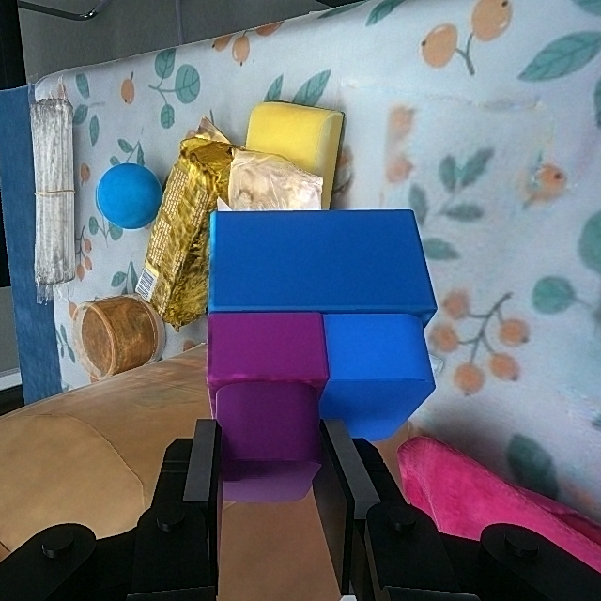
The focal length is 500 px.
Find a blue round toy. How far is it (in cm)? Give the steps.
Pixel: (140, 200)
Edge pixels: (118, 226), (140, 165)
Span in the image = sqrt((140 - 118)**2 + (226 - 165)**2) = 65 px
Physical span ~ 6.1 cm
Distance = focal length * physical span / span in the image = 500 * 6.1 / 65 = 46.9 cm
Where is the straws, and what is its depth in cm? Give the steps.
Pixel: (60, 274)
Edge pixels: (50, 79), (59, 302)
Span in the image = sqrt((59 - 50)**2 + (302 - 79)**2) = 223 px
Physical span ~ 25.8 cm
Distance = focal length * physical span / span in the image = 500 * 25.8 / 223 = 57.8 cm
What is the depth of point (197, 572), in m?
0.078
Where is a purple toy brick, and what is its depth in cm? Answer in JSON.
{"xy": [258, 366], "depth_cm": 12.7}
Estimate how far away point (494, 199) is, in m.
0.291
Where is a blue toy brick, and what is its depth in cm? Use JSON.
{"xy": [248, 266], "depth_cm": 14.3}
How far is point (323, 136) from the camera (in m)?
0.332
